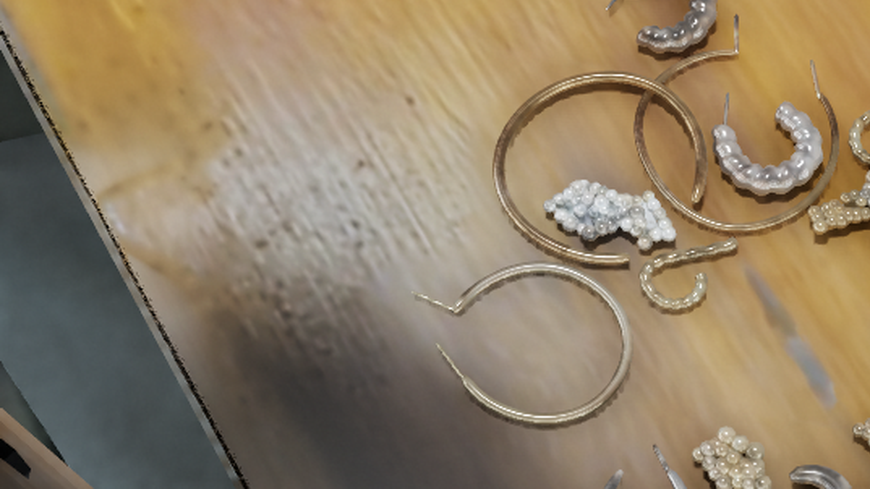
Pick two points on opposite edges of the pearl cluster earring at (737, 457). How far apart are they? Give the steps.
Real size ~ 1.8 cm
Opposite edges: (692, 457), (763, 457)
Apparent size = 763 - 692 = 71 px
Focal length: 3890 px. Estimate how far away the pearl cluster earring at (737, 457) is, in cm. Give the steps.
Distance from the camera = focal length * real size / apparent size = 3890 * 1.8 / 71 = 98.6 cm
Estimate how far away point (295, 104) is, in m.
1.04
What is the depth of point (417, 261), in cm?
101.4
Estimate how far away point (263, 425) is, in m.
0.99
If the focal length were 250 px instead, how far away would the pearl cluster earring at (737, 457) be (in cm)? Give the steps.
Distance from the camera = focal length * real size / apparent size = 250 * 1.8 / 71 = 6.3 cm
